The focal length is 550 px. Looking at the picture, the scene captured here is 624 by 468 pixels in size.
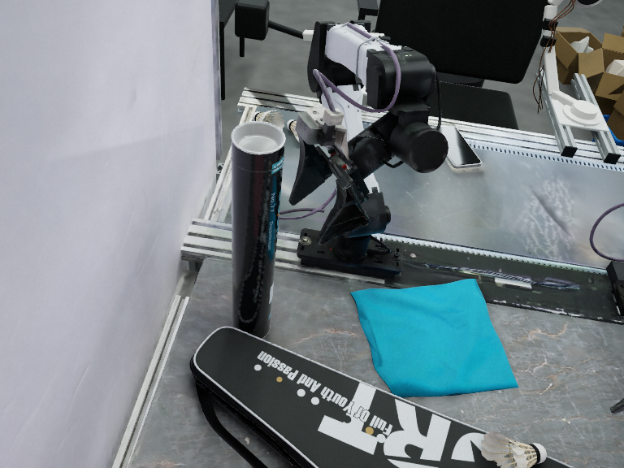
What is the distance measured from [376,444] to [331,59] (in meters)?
0.602

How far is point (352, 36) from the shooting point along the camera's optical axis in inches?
32.81

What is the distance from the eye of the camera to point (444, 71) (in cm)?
204.8

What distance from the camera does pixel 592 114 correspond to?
4.666ft

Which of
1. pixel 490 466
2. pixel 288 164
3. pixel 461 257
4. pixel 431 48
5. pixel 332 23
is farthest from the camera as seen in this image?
pixel 431 48

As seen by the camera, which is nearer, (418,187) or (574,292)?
(574,292)

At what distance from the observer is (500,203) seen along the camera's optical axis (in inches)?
47.93

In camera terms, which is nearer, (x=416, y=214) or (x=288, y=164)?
(x=416, y=214)

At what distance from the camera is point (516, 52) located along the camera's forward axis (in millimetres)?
1957

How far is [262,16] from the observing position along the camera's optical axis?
1523 millimetres

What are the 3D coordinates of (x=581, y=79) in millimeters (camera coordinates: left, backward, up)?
(-803, -1630, 462)

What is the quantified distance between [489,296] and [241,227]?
1.757 feet

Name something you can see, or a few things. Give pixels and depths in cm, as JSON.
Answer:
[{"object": "white shuttlecock", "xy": [494, 443], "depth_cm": 75.9}, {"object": "black shuttlecock tube", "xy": [258, 223], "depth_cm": 71.1}, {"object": "teal cloth", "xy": [438, 345], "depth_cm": 92.8}, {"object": "black badminton racket bag", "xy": [294, 399], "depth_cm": 79.7}]

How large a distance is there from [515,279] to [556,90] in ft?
2.372

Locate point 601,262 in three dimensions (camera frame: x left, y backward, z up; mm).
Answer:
(-592, -1117, -59)

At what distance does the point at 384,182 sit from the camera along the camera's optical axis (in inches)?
48.39

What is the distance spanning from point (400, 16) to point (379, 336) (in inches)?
54.18

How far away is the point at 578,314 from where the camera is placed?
101.3 cm
